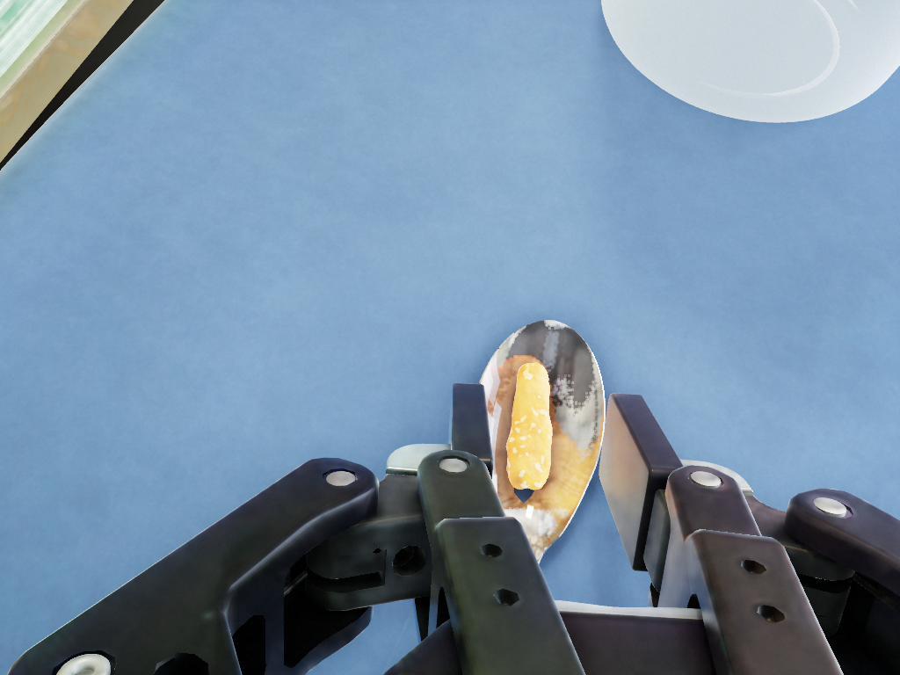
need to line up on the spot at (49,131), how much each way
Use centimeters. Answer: 14.7cm left, 6.0cm up
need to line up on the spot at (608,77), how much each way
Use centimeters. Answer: 3.2cm right, 7.6cm up
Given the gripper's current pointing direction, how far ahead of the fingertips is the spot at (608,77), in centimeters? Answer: approx. 11.7cm
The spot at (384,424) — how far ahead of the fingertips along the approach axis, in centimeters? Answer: approx. 2.0cm
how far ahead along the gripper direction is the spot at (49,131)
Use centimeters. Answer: approx. 8.4cm
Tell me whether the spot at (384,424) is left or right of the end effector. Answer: left
